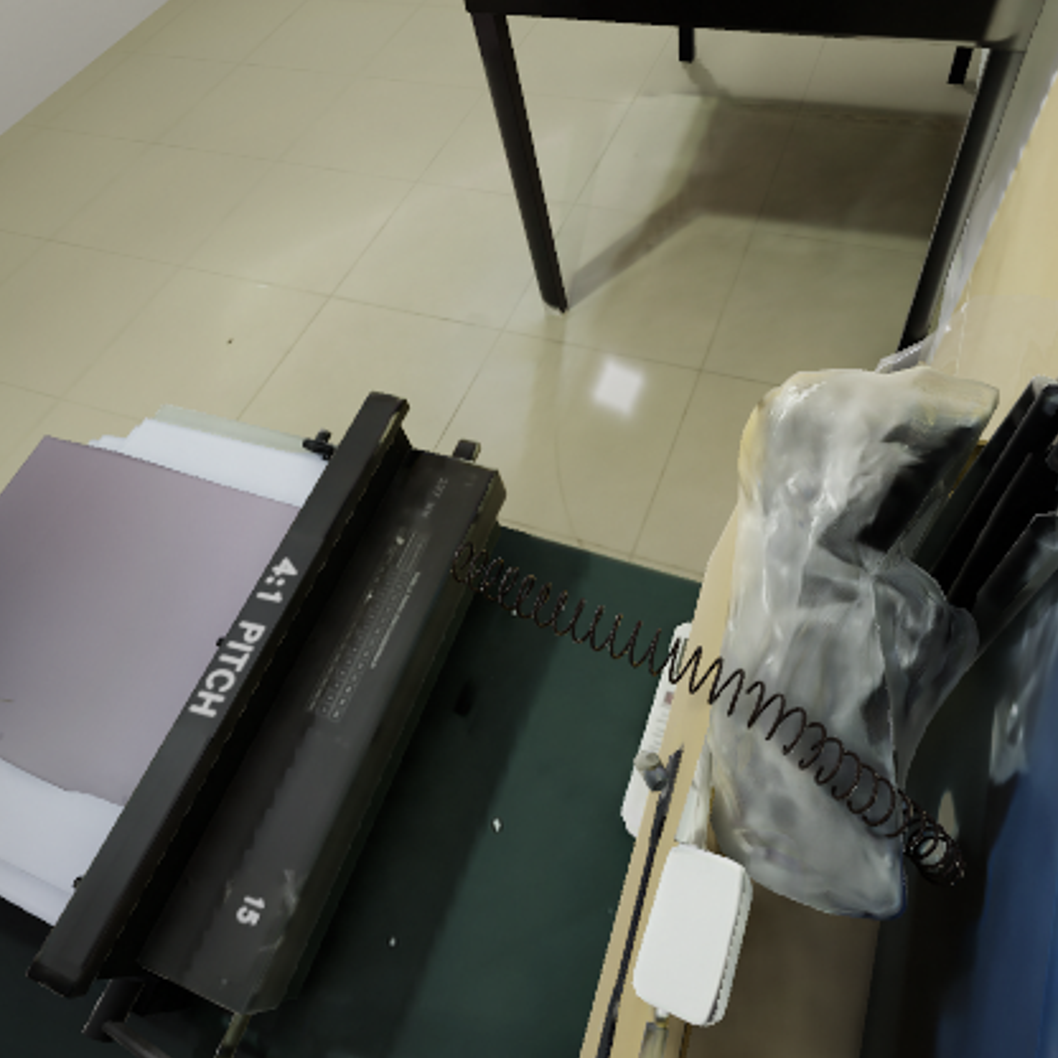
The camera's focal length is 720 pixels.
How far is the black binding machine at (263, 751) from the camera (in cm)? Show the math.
Real size ≈ 32.7 cm
Opposite edges: (206, 999), (334, 445)
Apparent size = √((334 − 206)² + (999 − 445)²) = 569 px
Depth = focal length × real size / apparent size = 720 × 32.7 / 569 = 41.4 cm
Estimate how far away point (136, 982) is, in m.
0.405
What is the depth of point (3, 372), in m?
1.869
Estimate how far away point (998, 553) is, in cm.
26.3
